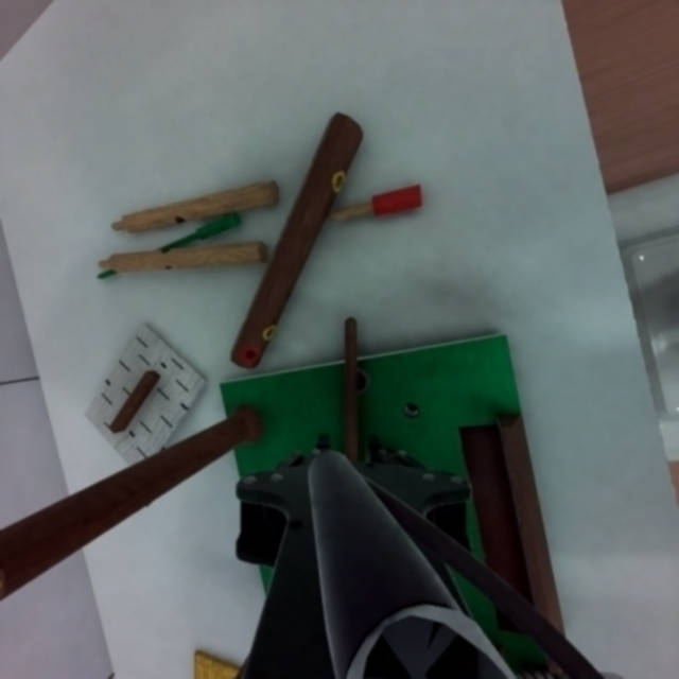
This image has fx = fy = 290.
[INFO] the log near (313, 204) distance from lens: 20.1 cm
[INFO] lens-to-square panel near (155, 371) distance: 28.7 cm
[INFO] spatial distance the rafter near (185, 209) to the square panel near (155, 371): 15.8 cm
[INFO] the rafter near (185, 209) camera range: 25.2 cm
[INFO] the log near (313, 204) / the red block near (380, 201) distance: 4.6 cm
